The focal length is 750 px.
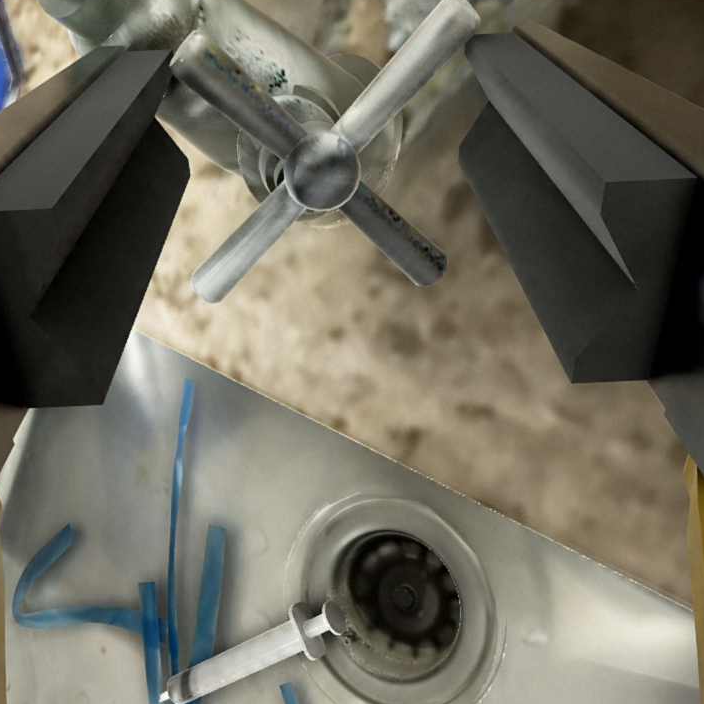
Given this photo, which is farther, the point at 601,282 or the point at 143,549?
the point at 143,549

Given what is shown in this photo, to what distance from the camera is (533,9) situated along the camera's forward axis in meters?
0.165

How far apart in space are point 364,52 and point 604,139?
4.94 inches

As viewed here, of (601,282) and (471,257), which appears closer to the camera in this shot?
(601,282)

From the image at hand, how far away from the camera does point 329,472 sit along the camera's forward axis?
0.369m

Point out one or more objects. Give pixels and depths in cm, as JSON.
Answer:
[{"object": "syringe", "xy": [261, 647], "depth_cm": 35.7}, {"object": "blue strip", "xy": [215, 573], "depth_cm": 38.8}]

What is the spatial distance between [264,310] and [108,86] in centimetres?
9.9

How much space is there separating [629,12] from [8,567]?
18.58 inches

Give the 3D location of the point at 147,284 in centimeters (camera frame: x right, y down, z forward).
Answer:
(-2.6, -0.8, 9.4)

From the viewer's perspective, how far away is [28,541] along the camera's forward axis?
46.8 cm

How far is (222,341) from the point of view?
0.655 feet

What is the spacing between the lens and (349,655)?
0.362 metres

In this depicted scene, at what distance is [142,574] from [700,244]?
413mm

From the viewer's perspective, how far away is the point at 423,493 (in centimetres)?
34.4

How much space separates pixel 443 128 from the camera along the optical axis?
173 millimetres

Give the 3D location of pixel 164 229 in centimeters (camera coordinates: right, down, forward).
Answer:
(-2.6, -1.7, 10.5)

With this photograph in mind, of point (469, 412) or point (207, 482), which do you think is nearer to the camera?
point (469, 412)

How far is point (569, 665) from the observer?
1.006 feet
